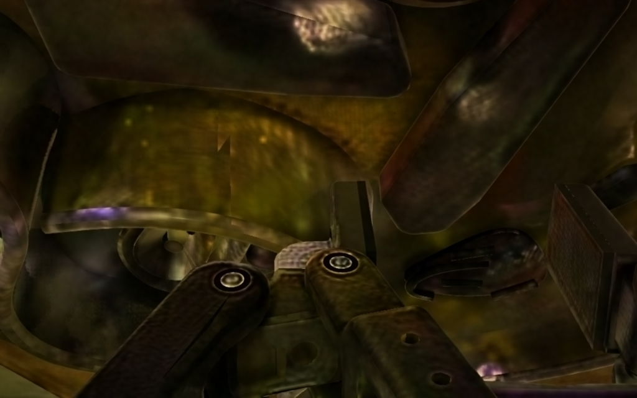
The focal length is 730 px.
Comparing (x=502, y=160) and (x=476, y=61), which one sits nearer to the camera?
(x=476, y=61)

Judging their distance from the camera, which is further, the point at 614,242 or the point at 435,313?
the point at 435,313

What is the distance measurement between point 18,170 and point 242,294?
67mm

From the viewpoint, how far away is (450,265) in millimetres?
257

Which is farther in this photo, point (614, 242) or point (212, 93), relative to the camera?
point (212, 93)

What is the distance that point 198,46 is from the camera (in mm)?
152

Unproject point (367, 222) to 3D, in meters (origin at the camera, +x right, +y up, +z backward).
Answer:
(0.010, -0.005, -0.146)

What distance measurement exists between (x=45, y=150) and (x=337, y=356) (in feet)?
0.302

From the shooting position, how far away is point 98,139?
0.590 ft

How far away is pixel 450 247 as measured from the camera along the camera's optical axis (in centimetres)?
25.4

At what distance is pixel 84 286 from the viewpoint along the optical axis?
9.53 inches

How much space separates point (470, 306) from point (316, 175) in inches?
4.41

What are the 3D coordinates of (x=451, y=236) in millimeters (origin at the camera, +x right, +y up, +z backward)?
(46, -13, -250)

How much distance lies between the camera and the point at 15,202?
150 millimetres

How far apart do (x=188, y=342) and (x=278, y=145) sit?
0.096m

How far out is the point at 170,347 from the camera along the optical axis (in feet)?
0.337

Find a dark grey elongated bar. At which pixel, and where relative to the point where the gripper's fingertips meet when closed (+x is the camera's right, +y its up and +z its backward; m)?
(460,168), offset (0.007, 0.013, -0.027)

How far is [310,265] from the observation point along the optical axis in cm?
12.4
